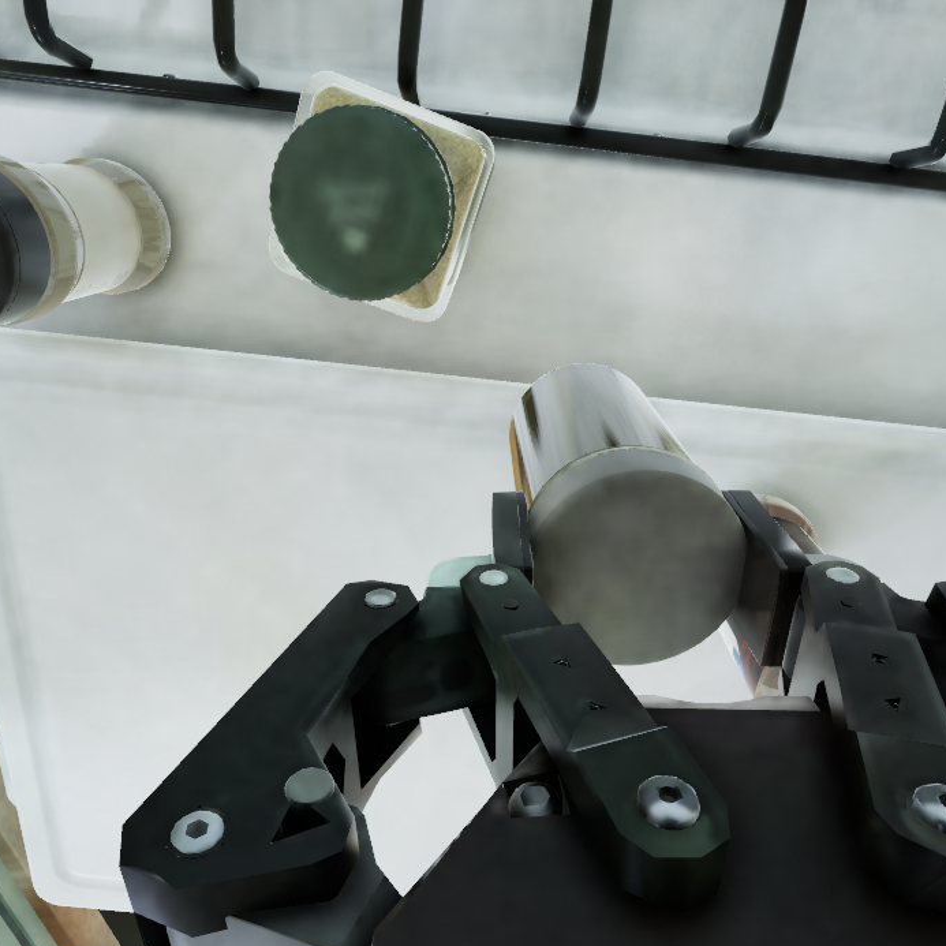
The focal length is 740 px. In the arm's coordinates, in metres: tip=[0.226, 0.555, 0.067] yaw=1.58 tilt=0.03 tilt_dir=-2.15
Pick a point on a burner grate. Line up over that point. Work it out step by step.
Burner grate: pixel (660, 145)
Spot straight below the gripper: (584, 442)
Offset right in the image ~ 0.031 m
Offset up in the image ~ 0.085 m
Image right, in the arm's axes = (cos(yaw), sin(yaw)) = (cos(1.58), sin(1.58)) = (-0.009, 1.000)
Image up, in the arm's axes = (-sin(yaw), cos(yaw)) = (-1.000, -0.009)
Move = offset right * image right + offset up * image up = 0.031 * (-0.009, 1.000) + 0.085 * (-1.000, -0.009) = (-0.085, 0.030) m
Goal = tip + move = (0.226, 0.555) + (-0.085, 0.030) = (0.141, 0.585) m
Distance to move = sqrt((-0.085)**2 + 0.030**2) = 0.090 m
Lined up to begin with (within 0.02 m)? 0.090 >= 0.02, so no
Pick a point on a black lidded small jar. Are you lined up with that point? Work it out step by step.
Black lidded small jar: pixel (77, 202)
Spot straight below the gripper: (584, 442)
Offset right in the image ~ -0.152 m
Offset up in the image ~ 0.068 m
Image right, in the arm's axes = (cos(yaw), sin(yaw)) = (cos(1.58), sin(1.58)) = (-0.009, 1.000)
Image up, in the arm's axes = (-sin(yaw), cos(yaw)) = (-1.000, -0.009)
Move = offset right * image right + offset up * image up = -0.152 * (-0.009, 1.000) + 0.068 * (-1.000, -0.009) = (-0.067, -0.153) m
Goal = tip + move = (0.226, 0.555) + (-0.067, -0.153) = (0.159, 0.402) m
Distance to move = sqrt((-0.067)**2 + (-0.153)**2) = 0.167 m
Lined up (within 0.02 m)? 0.167 >= 0.02, so no
